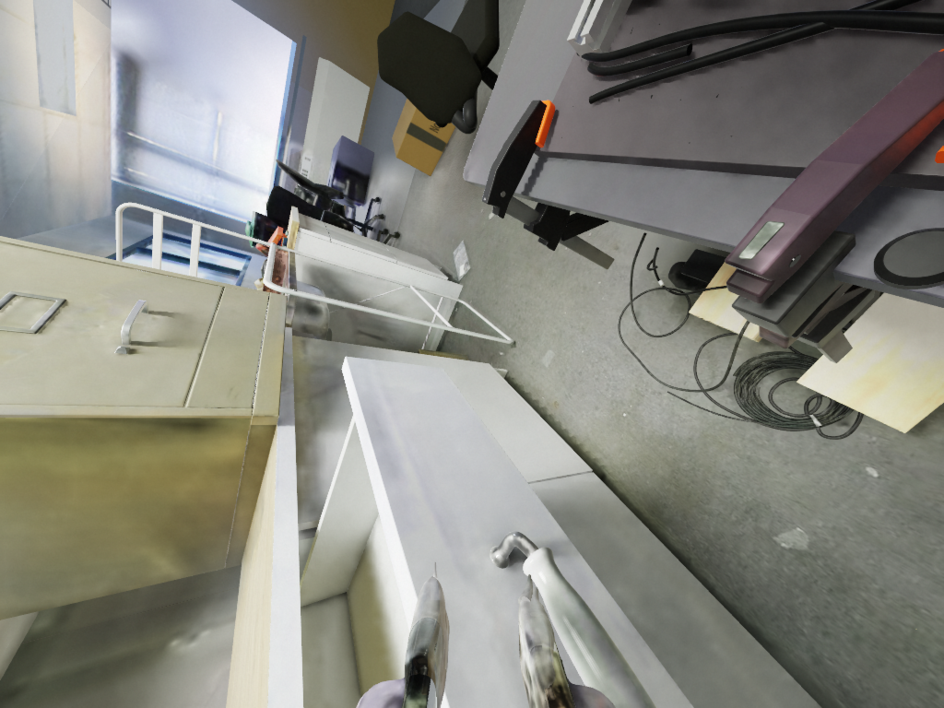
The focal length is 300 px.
I'm the arm. In my wrist camera, how far is the spot at (535, 117) above or below where I'm pointing (centimetres)? A rough figure will do. Positive means down. -33
What is the lateral distance, with direction, from the gripper tips to the spot at (535, 117) (centimetres)? A rough figure will do. Count right as positive. 6
Figure out whether the spot at (516, 475) lies left or right of the hand. right
Horizontal alignment with the spot at (512, 539) requires moving which way, left or right? right
Determine the axial distance between the fingertips and the spot at (512, 539). Report lengths in centimetres. A rough figure will do. 5
In the direction the fingers point, how far is the spot at (516, 475) ahead of the jaws (centimetres)? A rough figure will do. 14
Determine the axial distance between the fingertips and the spot at (535, 117). Report lengths in centimetres. A rough figure will do. 14
